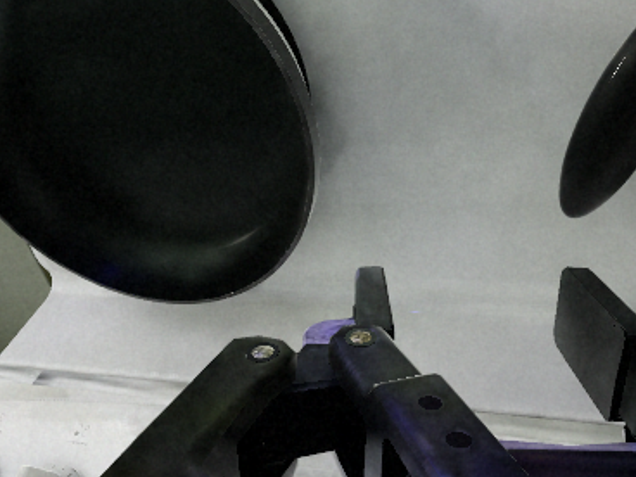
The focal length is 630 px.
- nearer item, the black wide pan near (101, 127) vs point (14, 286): The black wide pan near (101, 127)
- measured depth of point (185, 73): 40.0 cm
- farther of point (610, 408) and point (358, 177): Point (358, 177)
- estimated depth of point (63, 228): 48.7 cm
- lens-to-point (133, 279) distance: 48.4 cm
